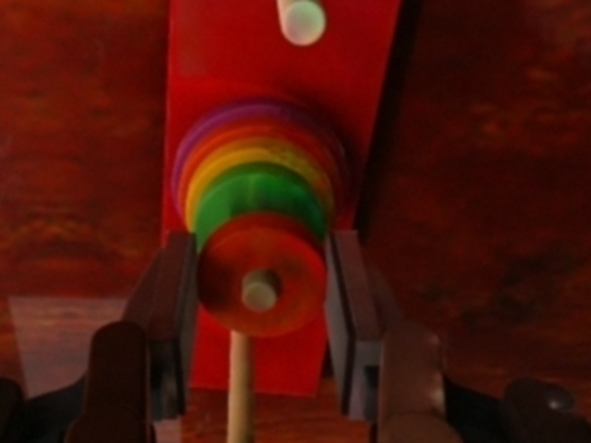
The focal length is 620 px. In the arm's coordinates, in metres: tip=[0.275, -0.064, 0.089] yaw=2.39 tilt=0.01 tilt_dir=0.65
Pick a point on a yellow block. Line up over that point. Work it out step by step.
Yellow block: at (242, 145)
Where the gripper would land: (260, 171)
Error right in the picture ~ -0.005 m
Error up in the picture ~ 0.019 m
Picture right, in the arm's axes = (cos(yaw), sin(yaw)) = (cos(2.39), sin(2.39)) = (-0.731, 0.683)
Picture up, in the arm's axes = (-sin(yaw), cos(yaw)) = (-0.683, -0.731)
Move = error right * picture right + error up * picture up = -0.005 * (-0.731, 0.683) + 0.019 * (-0.683, -0.731) = (-0.009, -0.017) m
Target = tip + move = (0.275, -0.064) + (-0.009, -0.017) = (0.266, -0.081) m
Distance to move = sqrt((-0.009)**2 + (-0.017)**2) = 0.019 m
Already lined up (within 0.02 m)? 0.019 < 0.02, so yes
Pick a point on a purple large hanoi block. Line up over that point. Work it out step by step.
Purple large hanoi block: at (311, 117)
Where the gripper would land: (260, 171)
Error right in the picture ~ 0.013 m
Error up in the picture ~ 0.019 m
Picture right, in the arm's axes = (cos(yaw), sin(yaw)) = (cos(2.39), sin(2.39)) = (-0.731, 0.683)
Picture up, in the arm's axes = (-sin(yaw), cos(yaw)) = (-0.683, -0.731)
Move = error right * picture right + error up * picture up = 0.013 * (-0.731, 0.683) + 0.019 * (-0.683, -0.731) = (-0.022, -0.005) m
Target = tip + move = (0.275, -0.064) + (-0.022, -0.005) = (0.253, -0.069) m
Distance to move = sqrt((-0.022)**2 + (-0.005)**2) = 0.023 m
Already lined up (within 0.02 m)? 0.023 >= 0.02, so no
